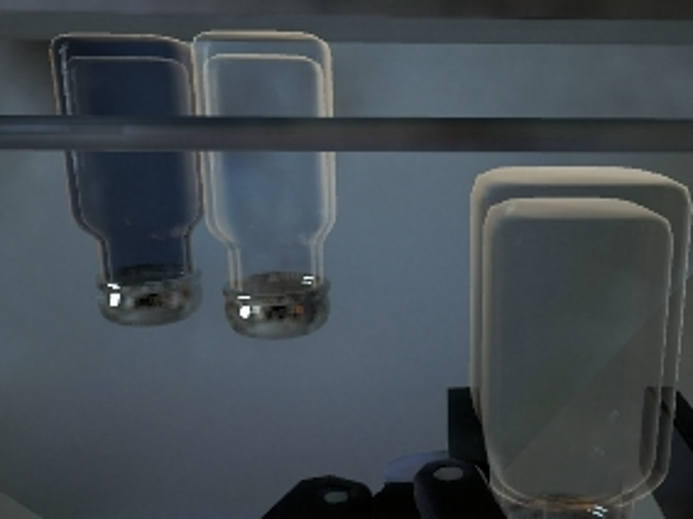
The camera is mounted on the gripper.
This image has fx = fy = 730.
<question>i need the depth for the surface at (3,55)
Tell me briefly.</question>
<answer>The depth is 0.295 metres.</answer>
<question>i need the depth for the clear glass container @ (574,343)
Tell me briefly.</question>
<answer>The depth is 0.127 metres.</answer>
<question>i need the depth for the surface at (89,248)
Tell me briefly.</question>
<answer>The depth is 0.353 metres.</answer>
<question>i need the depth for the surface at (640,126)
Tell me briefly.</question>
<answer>The depth is 0.201 metres.</answer>
